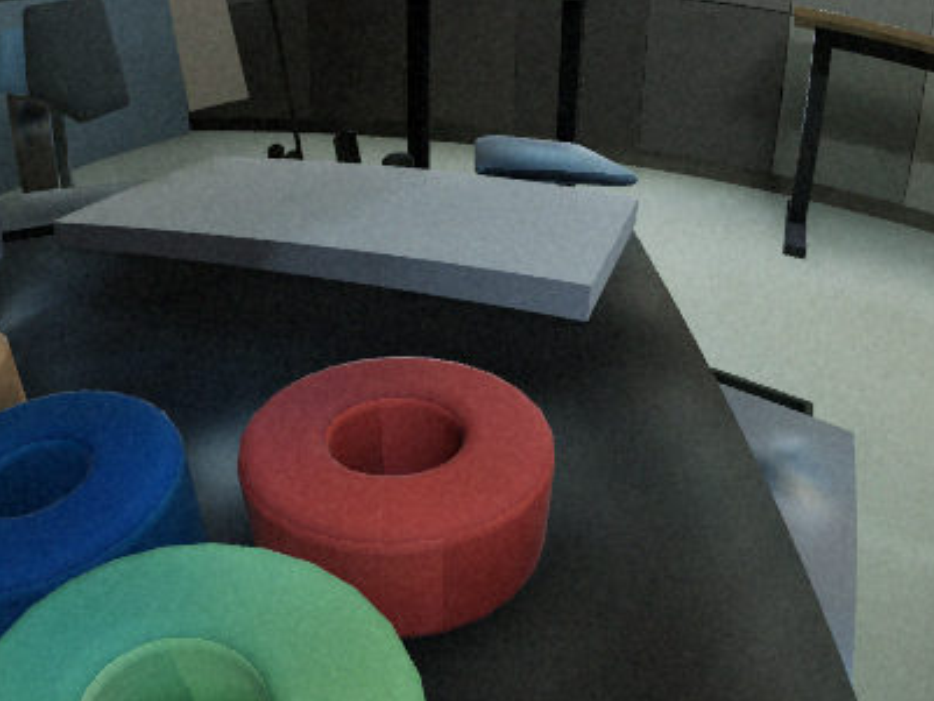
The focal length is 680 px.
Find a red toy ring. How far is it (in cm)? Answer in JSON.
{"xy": [453, 534], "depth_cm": 6.0}
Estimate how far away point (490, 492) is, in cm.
6.4
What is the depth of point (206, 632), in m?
0.049
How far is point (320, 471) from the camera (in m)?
0.066
